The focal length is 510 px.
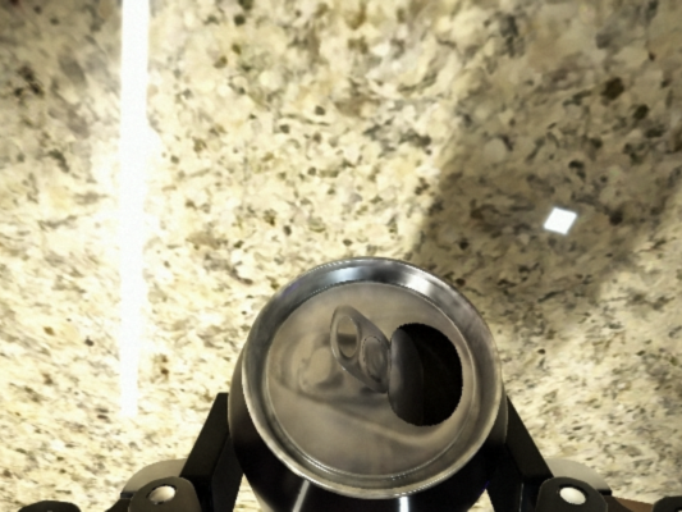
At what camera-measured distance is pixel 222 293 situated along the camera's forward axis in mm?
248

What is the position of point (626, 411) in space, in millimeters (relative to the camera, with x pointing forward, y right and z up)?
(281, 158, -86)

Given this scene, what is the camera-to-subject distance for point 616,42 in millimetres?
171

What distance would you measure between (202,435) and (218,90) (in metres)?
0.125

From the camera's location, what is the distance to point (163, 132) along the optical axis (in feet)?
0.658

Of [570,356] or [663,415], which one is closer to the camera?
[570,356]

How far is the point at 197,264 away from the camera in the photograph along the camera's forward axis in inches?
9.37

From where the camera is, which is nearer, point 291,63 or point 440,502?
point 440,502

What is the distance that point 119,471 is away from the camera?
1.136ft

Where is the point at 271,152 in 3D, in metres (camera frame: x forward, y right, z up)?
(0.203, -0.027, 0.041)

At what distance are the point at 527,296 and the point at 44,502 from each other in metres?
0.202

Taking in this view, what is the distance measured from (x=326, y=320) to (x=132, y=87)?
0.129 metres

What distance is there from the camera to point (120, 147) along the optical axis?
0.674ft

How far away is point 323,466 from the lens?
3.91 inches

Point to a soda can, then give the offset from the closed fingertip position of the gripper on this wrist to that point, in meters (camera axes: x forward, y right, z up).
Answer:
(349,337), offset (-0.034, -0.004, 0.027)

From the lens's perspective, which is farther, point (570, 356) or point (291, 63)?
point (570, 356)

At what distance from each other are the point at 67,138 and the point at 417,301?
0.162 metres

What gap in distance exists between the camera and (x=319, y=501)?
0.322 feet
